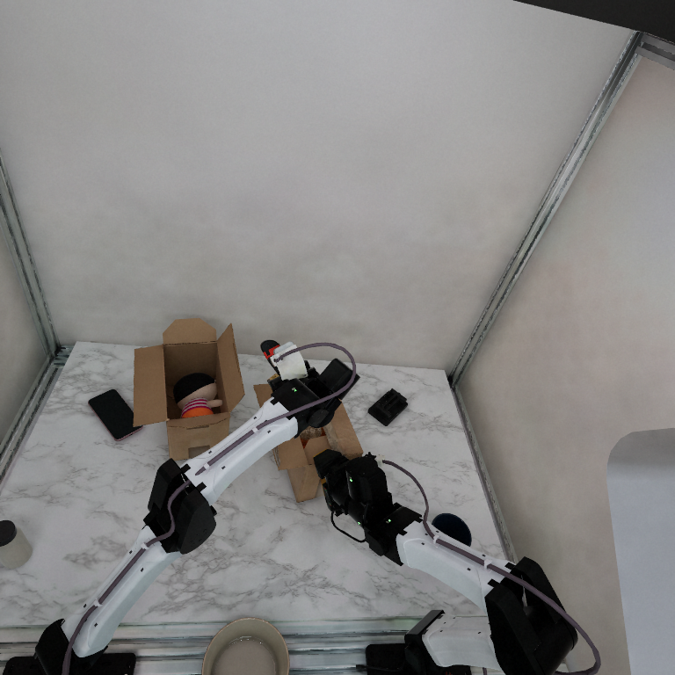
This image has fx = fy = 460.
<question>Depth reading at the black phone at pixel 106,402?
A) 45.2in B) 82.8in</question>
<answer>A)</answer>
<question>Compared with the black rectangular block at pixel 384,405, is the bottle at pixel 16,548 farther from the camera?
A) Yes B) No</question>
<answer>B)</answer>
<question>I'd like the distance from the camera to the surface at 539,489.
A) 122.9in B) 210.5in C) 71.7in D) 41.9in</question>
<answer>D)</answer>
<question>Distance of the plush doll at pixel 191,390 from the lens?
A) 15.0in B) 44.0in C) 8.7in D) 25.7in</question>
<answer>B)</answer>
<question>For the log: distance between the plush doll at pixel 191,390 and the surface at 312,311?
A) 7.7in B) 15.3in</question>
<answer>B)</answer>
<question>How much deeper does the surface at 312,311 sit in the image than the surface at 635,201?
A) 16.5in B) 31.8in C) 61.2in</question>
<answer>A)</answer>
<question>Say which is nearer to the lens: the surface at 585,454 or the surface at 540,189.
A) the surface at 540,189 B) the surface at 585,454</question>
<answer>B)</answer>
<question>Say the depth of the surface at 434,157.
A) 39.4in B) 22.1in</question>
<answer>A)</answer>
